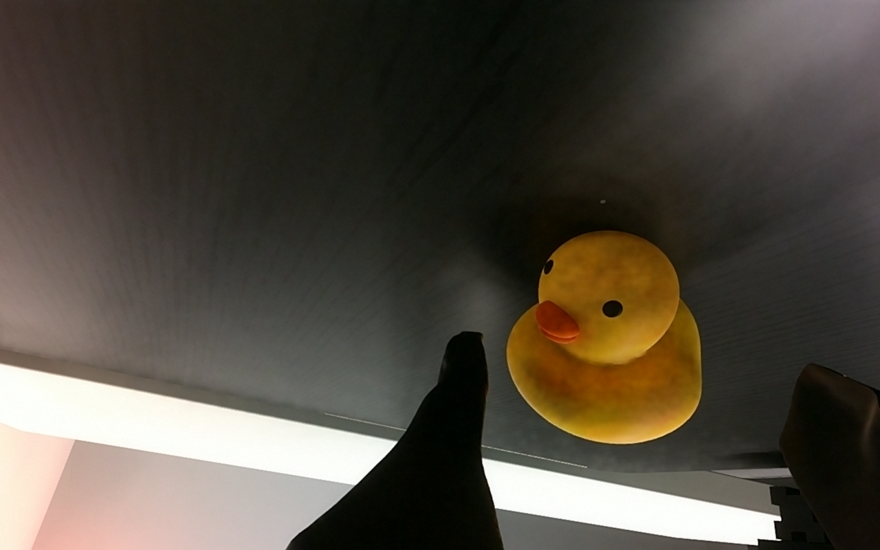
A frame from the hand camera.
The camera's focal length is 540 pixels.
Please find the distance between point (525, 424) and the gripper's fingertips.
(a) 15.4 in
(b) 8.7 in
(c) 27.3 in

(b) 8.7 in

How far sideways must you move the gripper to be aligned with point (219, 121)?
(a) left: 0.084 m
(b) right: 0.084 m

(a) left: 0.084 m

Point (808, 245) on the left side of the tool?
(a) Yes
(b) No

(b) No

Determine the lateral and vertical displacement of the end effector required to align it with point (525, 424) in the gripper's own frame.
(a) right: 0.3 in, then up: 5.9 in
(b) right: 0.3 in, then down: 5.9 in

(b) right: 0.3 in, then down: 5.9 in

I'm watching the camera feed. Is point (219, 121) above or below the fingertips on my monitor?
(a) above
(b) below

(a) above

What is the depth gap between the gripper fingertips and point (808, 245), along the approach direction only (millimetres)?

11 mm

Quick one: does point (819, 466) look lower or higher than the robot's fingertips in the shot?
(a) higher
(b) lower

(b) lower

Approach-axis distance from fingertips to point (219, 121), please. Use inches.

0.3 in

